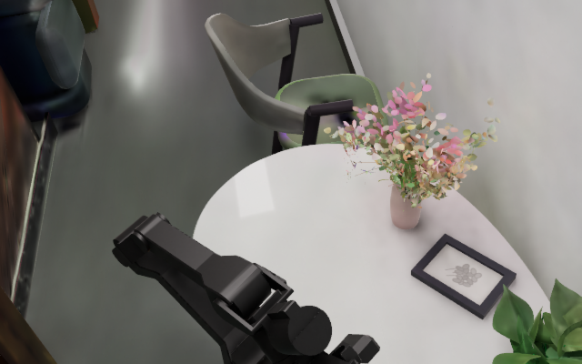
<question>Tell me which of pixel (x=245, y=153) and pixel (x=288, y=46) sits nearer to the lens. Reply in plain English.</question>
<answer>Between pixel (x=245, y=153) and pixel (x=288, y=46), the one that comes first in depth is pixel (x=288, y=46).</answer>
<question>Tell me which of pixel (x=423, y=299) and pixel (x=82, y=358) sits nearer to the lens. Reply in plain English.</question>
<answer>Between pixel (x=423, y=299) and pixel (x=82, y=358), the one that comes first in depth is pixel (x=423, y=299).</answer>
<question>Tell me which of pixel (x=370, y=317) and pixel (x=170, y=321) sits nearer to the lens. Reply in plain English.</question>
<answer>Between pixel (x=370, y=317) and pixel (x=170, y=321), the one that comes first in depth is pixel (x=370, y=317).</answer>
